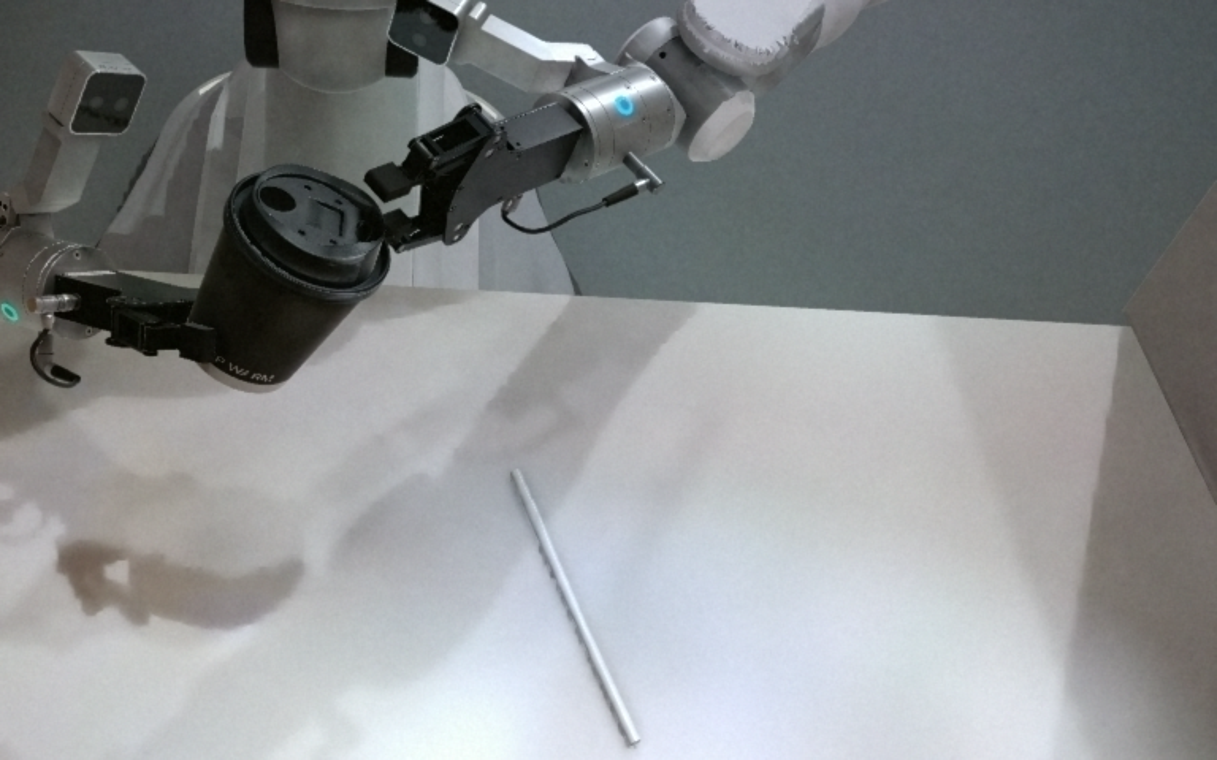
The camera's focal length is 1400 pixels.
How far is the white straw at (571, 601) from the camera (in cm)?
99.9
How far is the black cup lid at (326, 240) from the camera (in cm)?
71.2
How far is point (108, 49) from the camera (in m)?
2.070
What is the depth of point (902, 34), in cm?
240.4
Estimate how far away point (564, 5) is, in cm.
229.7
